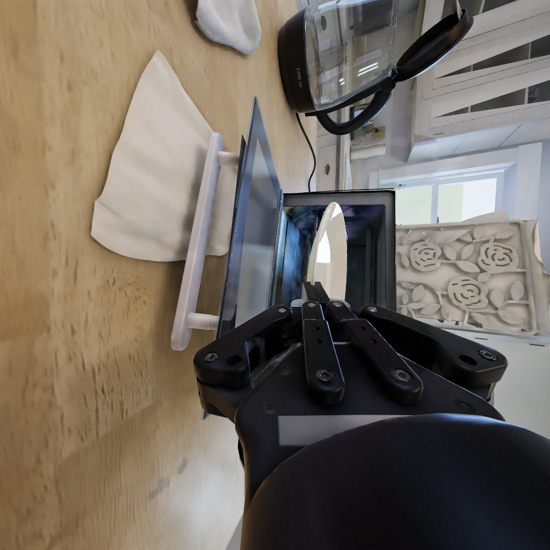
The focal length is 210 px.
**Question:** Which one is closer up, the white plate at 332,261 or the glass kettle at 340,49?
**Answer:** The white plate

**Question:** What is the distance between the camera and the napkin holder at 497,302? (in centimetres) A rough figure will do. Spell it out.
**Answer:** Twenty-seven centimetres

**Question:** What's the front-to-back distance from the point at 430,398 to the point at 138,192, relative to the camera? (in centimetres) A rough figure will do. Spell it out.
**Answer:** Eight centimetres

**Question:** Verify: the point at 353,271 has smaller depth from the camera than the point at 224,36. Reply YES or NO.
**Answer:** NO

**Question:** I need to know: is the point at 46,402 over 9 centimetres from the camera? Reply YES or NO.
**Answer:** YES

**Question:** Could you check which is nearer to the camera, the point at 5,439 or the point at 119,133?
**Answer:** The point at 5,439

**Question:** How far do you reckon the napkin holder at 497,302 is from the glass kettle at 340,49? (in centimetres) A rough figure will do. Spell it out.
**Answer:** Forty-seven centimetres

**Question:** I want to know how far the white plate at 332,261 is from the point at 430,398. (in centimetres) A rough figure will do. Spell it out.
**Answer:** Twenty-two centimetres

